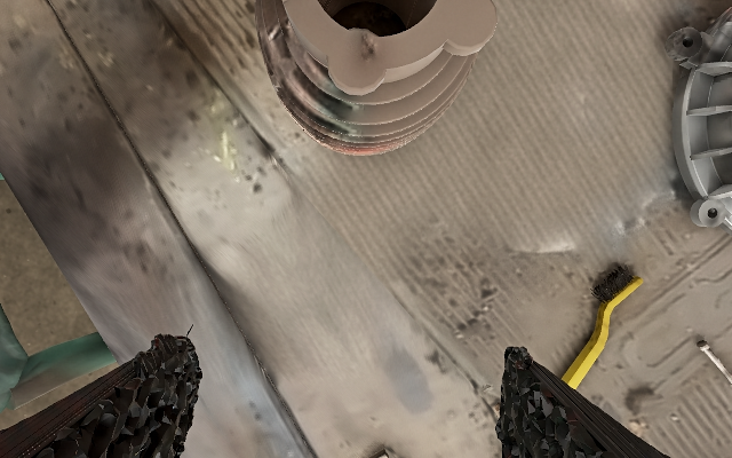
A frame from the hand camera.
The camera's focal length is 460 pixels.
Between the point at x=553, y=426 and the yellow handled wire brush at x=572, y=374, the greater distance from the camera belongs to the yellow handled wire brush at x=572, y=374.
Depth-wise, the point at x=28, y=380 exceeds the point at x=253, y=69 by 0.229 m.
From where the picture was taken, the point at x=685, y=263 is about 0.331 m away.
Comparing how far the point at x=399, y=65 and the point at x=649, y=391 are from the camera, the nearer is the point at x=399, y=65.
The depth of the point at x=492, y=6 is 0.203 m.
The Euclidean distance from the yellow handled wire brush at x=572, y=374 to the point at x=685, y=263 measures 0.115 m.
